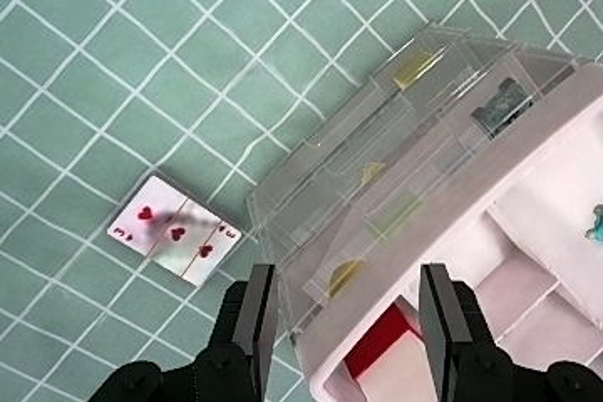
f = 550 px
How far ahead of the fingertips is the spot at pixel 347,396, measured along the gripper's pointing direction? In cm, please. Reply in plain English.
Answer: Still 6.9 cm.
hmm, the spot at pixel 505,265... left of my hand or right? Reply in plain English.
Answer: Right, I think.
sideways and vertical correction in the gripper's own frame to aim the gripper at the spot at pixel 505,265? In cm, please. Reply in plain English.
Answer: It's 8.5 cm to the right and 5.9 cm down.
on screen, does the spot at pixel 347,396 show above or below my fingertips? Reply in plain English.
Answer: The spot at pixel 347,396 appears below the fingertips in the frame.
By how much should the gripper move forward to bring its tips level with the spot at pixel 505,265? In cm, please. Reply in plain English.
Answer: 10.7 cm more.
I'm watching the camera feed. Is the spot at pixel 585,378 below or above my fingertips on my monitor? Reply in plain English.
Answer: In the shot, the spot at pixel 585,378 is below the fingertips.
